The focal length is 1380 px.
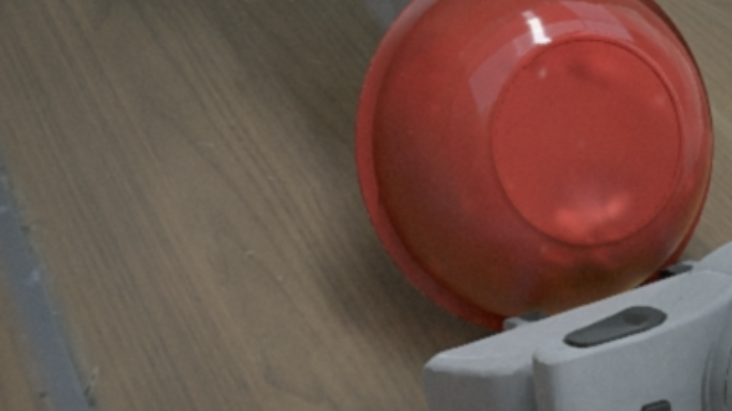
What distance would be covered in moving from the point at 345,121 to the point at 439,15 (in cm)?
15.6

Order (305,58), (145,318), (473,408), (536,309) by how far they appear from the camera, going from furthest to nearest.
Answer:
(305,58) → (145,318) → (536,309) → (473,408)

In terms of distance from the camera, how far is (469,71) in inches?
21.25

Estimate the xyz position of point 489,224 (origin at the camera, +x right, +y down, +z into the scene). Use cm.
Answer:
(4.9, 0.7, 54.1)

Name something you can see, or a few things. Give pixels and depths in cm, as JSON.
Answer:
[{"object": "red bowl", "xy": [579, 181], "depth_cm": 54.4}]

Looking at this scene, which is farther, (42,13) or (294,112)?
(42,13)

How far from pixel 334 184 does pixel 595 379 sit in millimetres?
278

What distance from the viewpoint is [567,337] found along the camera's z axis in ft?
1.424

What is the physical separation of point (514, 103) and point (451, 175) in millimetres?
38

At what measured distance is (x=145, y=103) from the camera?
0.726m

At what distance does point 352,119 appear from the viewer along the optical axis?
2.344 feet

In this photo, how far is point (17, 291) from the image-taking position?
2.052 feet

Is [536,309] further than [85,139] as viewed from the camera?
No

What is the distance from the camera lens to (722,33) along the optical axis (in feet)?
2.525

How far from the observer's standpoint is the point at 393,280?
2.058 ft

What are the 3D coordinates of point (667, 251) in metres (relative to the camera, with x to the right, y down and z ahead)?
(0.126, 0.019, 0.573)

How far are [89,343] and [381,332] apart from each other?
0.126m

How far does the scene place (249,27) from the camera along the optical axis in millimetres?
777
